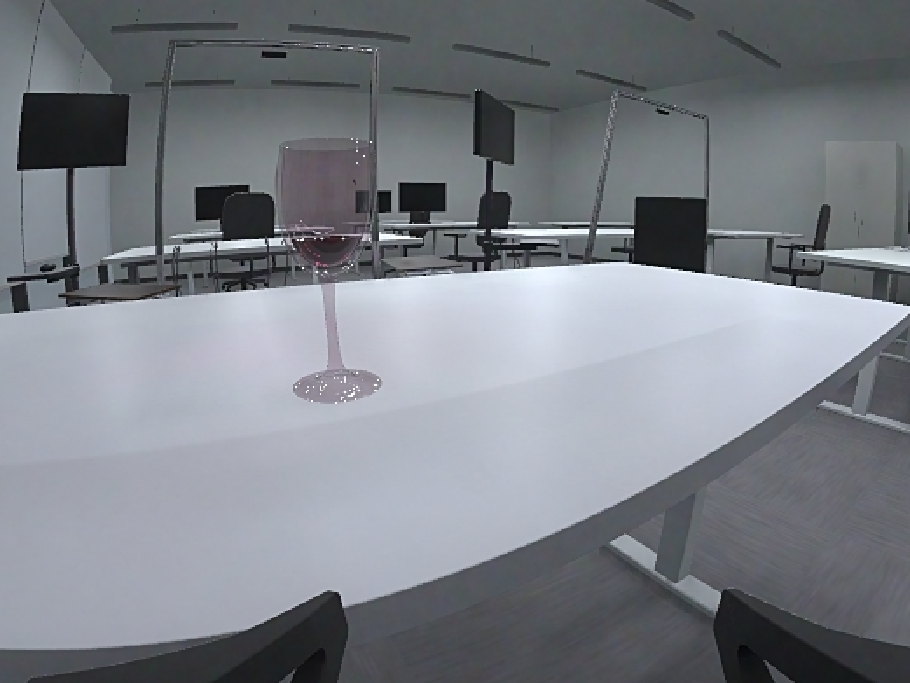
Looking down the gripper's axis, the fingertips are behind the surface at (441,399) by 257mm.
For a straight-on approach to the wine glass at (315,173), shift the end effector 144mm to the left and 135mm up.
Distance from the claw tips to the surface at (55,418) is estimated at 385mm.
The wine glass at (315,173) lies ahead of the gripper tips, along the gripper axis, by 223mm.
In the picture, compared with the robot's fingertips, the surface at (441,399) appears higher.
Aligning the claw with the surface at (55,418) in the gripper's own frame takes 358mm to the left and 35mm down.
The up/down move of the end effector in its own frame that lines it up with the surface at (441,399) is 30mm down.
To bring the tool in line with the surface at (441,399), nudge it left.
